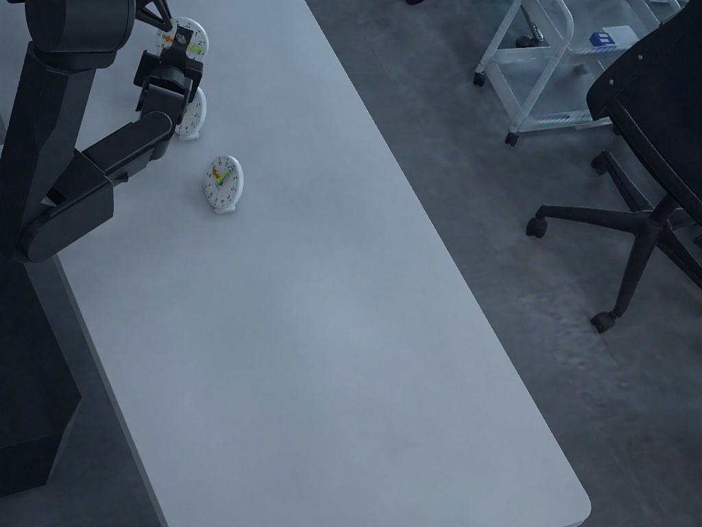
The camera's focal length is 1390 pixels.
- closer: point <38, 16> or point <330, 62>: point <38, 16>
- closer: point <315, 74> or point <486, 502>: point <486, 502>
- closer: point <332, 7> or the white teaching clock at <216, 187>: the white teaching clock at <216, 187>
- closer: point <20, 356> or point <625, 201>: point <20, 356>
